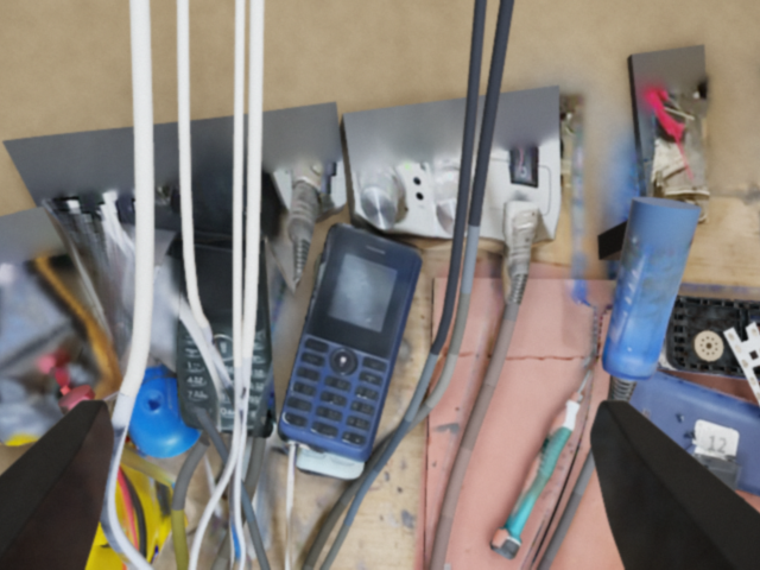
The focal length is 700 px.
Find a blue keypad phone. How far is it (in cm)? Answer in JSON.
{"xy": [365, 328], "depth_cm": 37.2}
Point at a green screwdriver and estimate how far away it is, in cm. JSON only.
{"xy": [542, 472], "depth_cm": 37.8}
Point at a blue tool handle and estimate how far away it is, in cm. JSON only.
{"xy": [641, 306], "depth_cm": 34.0}
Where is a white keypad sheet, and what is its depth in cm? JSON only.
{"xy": [743, 353], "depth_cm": 39.3}
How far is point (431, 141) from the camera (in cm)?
39.3
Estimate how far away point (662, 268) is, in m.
0.332
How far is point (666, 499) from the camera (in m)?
0.100
